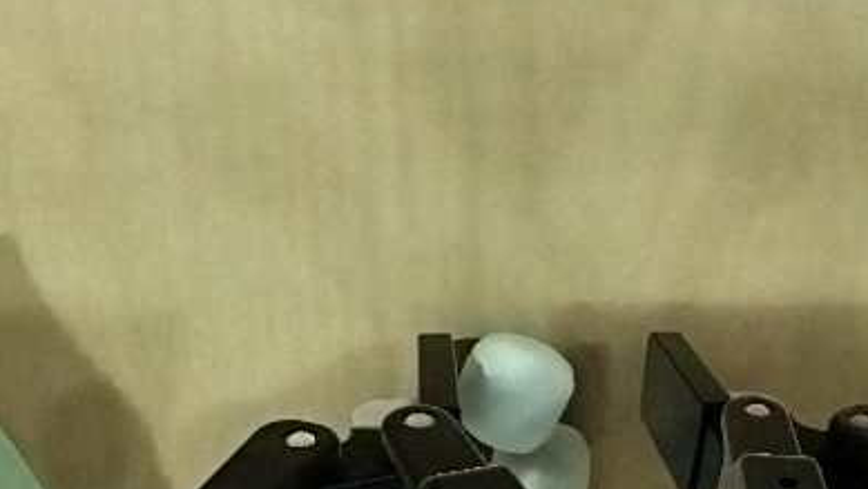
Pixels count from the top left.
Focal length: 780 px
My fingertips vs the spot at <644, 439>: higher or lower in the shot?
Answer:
Higher
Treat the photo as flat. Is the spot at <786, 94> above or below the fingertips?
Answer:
Above
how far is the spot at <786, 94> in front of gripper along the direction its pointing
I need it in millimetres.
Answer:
14 mm
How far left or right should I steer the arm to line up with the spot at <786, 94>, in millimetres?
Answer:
Right by 57 mm
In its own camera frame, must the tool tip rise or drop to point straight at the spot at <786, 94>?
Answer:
Up
